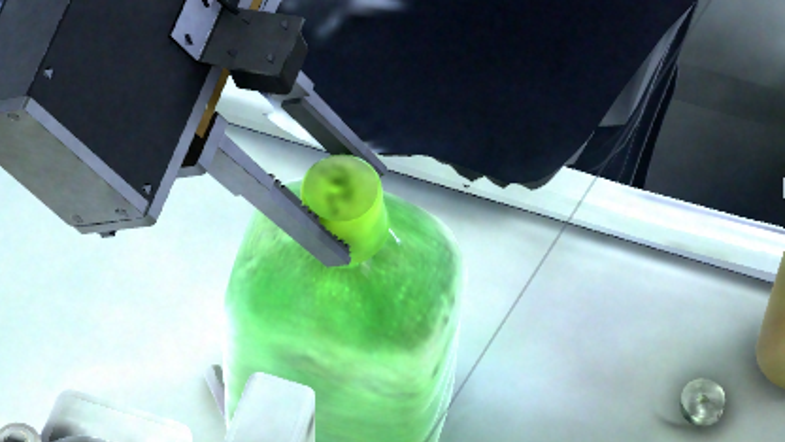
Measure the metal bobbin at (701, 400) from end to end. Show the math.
Real size ≈ 2.1 cm
Opposite edges: (696, 424), (707, 379)
Apparent size = √((707 − 696)² + (424 − 379)²) = 46 px
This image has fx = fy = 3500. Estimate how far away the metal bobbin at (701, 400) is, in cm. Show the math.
Depth = focal length × real size ÷ apparent size = 3500 × 2.1 ÷ 46 = 159.8 cm
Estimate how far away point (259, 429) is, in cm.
136.9
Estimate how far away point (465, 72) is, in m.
1.669
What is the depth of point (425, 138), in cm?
166.3
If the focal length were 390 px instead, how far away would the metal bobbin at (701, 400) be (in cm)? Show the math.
Depth = focal length × real size ÷ apparent size = 390 × 2.1 ÷ 46 = 17.8 cm
